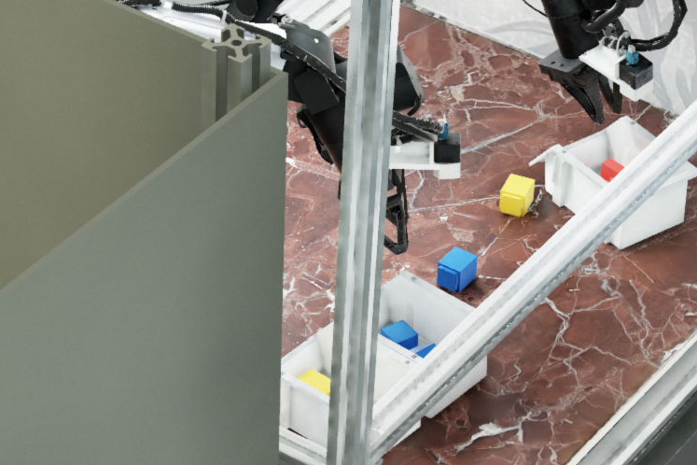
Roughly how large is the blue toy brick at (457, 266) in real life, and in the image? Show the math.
Real size ≈ 5.1 cm
Edges: (448, 289), (464, 251)
Size in the image = √((464 − 448)² + (289 − 251)²) = 41 px
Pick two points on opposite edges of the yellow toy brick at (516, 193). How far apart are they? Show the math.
Real size ≈ 5.1 cm
Edges: (512, 214), (521, 176)
Size in the image = √((521 − 512)² + (214 − 176)²) = 39 px
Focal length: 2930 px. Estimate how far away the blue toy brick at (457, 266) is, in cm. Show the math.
Depth = focal length × real size / size in the image = 2930 × 5.1 / 41 = 364.5 cm
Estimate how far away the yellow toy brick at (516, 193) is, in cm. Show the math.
Depth = focal length × real size / size in the image = 2930 × 5.1 / 39 = 383.2 cm
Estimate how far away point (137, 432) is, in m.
2.290
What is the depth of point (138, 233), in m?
2.173
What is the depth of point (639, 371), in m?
3.390
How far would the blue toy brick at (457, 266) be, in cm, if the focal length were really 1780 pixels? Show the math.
Depth = focal length × real size / size in the image = 1780 × 5.1 / 41 = 221.4 cm
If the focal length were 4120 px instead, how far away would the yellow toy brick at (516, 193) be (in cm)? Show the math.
Depth = focal length × real size / size in the image = 4120 × 5.1 / 39 = 538.8 cm
